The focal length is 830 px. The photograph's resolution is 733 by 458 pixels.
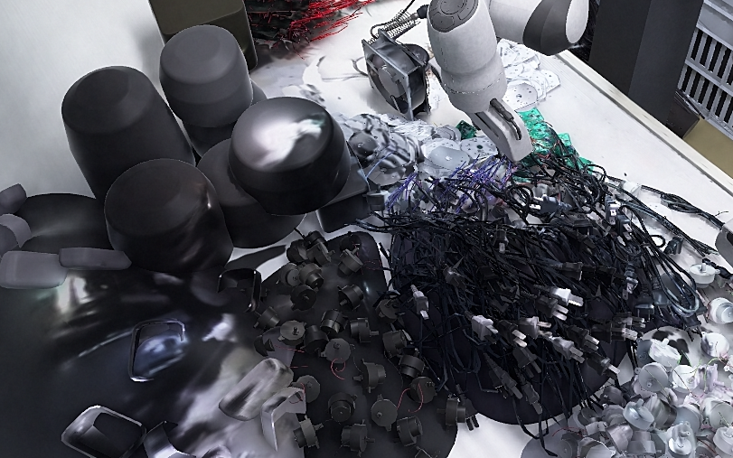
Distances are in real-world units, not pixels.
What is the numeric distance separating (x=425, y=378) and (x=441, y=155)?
375 mm

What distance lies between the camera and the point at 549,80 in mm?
1424

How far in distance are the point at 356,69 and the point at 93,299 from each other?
0.640 metres

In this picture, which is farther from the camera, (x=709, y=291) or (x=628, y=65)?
(x=628, y=65)

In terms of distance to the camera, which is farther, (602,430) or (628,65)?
(628,65)

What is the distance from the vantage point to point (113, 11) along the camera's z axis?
64.51 inches

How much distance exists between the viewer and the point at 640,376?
1.035m

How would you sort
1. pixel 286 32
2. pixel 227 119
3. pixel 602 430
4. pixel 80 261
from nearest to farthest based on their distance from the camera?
pixel 602 430
pixel 80 261
pixel 227 119
pixel 286 32

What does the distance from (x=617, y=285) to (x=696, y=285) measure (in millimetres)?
160

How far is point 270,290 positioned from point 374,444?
0.281 metres

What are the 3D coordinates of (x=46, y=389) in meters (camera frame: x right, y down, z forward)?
(-0.415, 0.209, 1.065)

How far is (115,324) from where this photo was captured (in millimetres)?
1090

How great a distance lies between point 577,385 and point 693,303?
213 mm

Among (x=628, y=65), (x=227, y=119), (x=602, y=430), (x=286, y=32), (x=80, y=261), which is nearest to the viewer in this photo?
(x=602, y=430)

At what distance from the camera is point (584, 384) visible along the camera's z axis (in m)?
1.042

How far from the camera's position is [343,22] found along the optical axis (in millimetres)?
1565

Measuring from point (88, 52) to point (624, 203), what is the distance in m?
1.021

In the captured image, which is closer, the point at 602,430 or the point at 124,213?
the point at 602,430

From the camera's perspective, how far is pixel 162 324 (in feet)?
3.545

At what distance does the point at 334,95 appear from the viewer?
4.757 ft

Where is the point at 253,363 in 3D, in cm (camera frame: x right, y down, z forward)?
(-14.9, 17.7, 108.8)

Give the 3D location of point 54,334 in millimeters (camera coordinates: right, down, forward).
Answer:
(-414, 140, 1088)

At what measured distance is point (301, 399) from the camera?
106.0 centimetres
